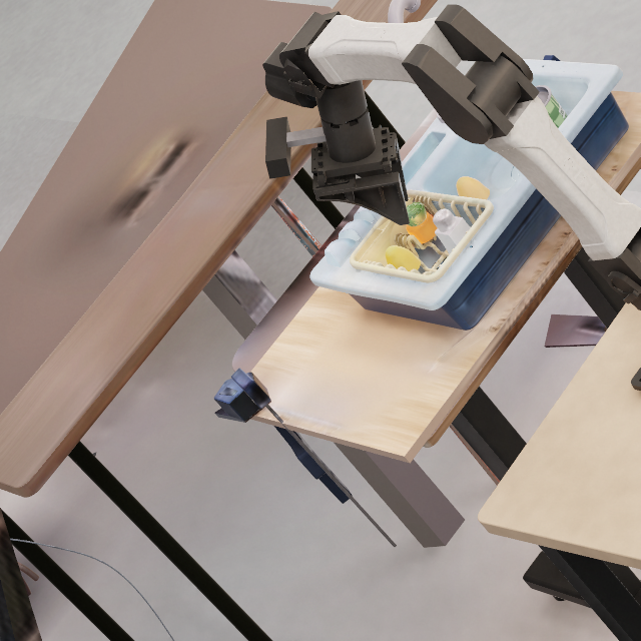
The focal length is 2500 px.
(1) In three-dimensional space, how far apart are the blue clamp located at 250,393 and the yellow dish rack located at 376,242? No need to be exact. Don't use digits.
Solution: twenty-four centimetres
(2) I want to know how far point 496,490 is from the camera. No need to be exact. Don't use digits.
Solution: two hundred eighty-four centimetres
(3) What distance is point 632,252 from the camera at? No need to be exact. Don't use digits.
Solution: two hundred seventy-five centimetres
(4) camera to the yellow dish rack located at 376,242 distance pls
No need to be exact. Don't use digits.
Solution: three hundred ten centimetres
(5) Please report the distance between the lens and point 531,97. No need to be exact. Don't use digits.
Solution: two hundred sixty-nine centimetres
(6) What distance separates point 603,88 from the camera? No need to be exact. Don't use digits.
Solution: three hundred five centimetres
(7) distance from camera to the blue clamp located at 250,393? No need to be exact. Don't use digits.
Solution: three hundred eight centimetres
